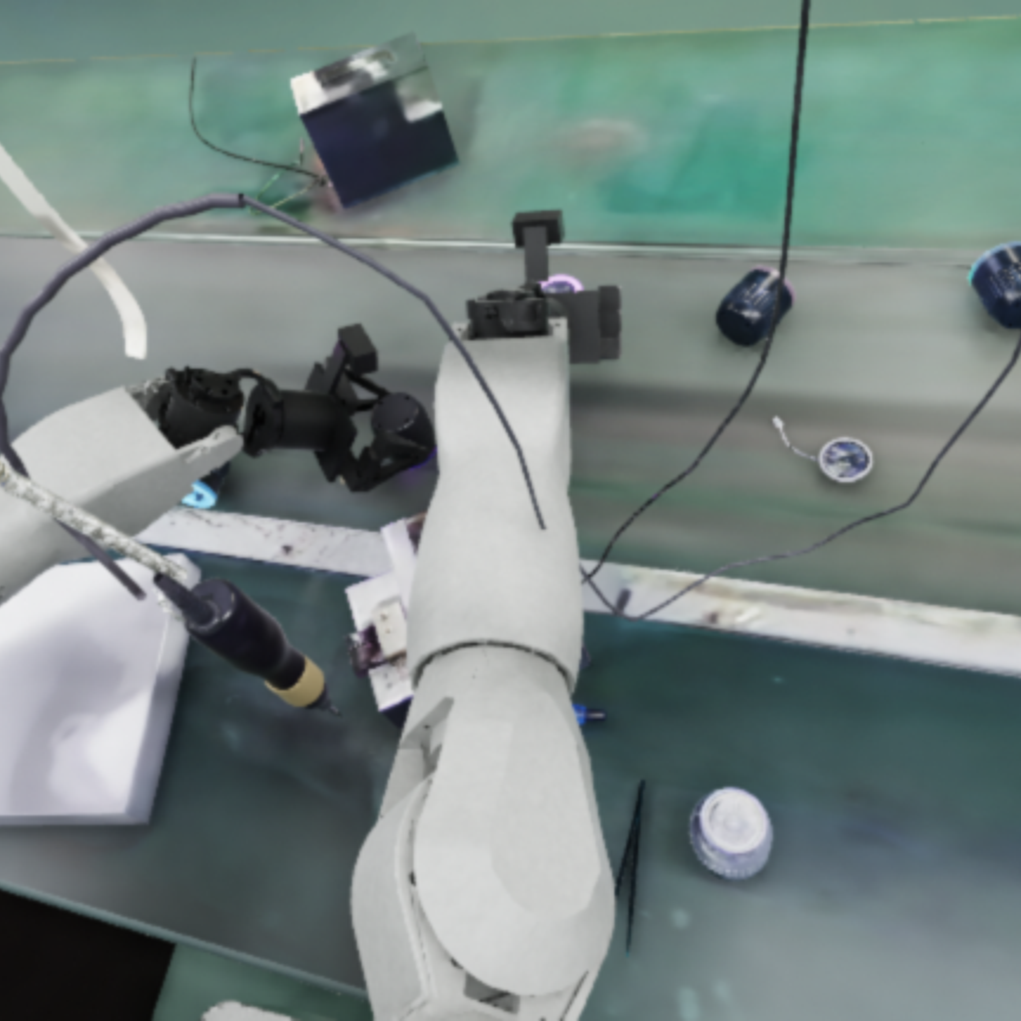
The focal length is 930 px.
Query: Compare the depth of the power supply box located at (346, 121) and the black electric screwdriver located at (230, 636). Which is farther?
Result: The power supply box.
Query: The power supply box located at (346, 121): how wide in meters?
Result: 0.162 meters.
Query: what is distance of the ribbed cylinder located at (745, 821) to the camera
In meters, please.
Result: 0.659 meters.
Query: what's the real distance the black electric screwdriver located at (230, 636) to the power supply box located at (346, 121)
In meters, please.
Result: 0.756 meters.
